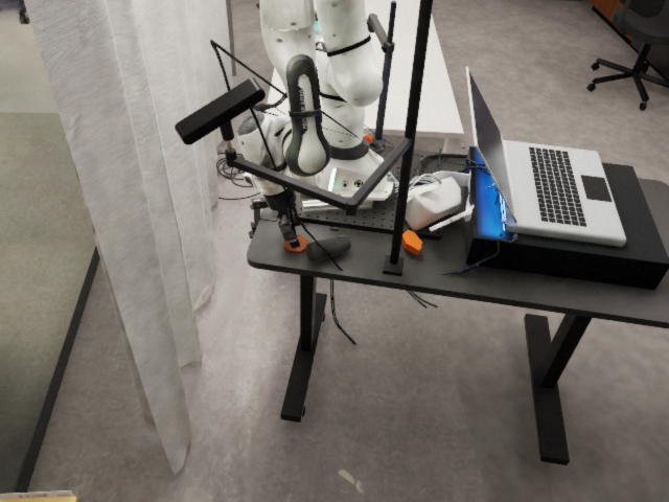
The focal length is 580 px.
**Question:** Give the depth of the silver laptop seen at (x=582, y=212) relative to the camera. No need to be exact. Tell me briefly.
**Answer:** Around 5 ft.

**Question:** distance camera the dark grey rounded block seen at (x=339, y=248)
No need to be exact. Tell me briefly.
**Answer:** Around 5 ft.

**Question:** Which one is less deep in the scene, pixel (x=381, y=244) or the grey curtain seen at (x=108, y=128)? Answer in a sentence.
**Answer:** The grey curtain seen at (x=108, y=128) is the nearer one.

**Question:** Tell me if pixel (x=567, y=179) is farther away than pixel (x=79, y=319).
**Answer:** No

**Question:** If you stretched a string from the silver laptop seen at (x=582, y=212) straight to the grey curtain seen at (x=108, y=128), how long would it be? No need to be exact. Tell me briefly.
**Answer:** Somewhere around 4 ft.

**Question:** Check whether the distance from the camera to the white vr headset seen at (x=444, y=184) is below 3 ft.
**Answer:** No

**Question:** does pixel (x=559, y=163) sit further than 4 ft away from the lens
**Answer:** Yes

